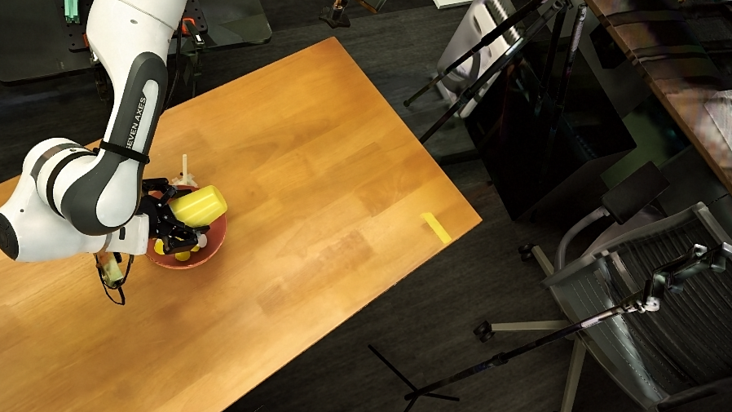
Input: What's the distance from my viewpoint to pixel (707, 17)?
A) 64 cm B) 37 cm C) 112 cm D) 194 cm
Output: D) 194 cm
Input: does the camera sit more than 100 cm from pixel (416, 126)
A) No B) Yes
Output: B) Yes
Input: Determine whether pixel (76, 314) is positioned farther from the camera than pixel (258, 88).
A) Yes B) No
Output: B) No
Input: Pixel (217, 351) — depth?
A) 240 cm B) 520 cm C) 111 cm
Output: C) 111 cm
Input: Estimate the distance between the camera and pixel (523, 139).
A) 630 cm B) 365 cm C) 212 cm
Output: C) 212 cm
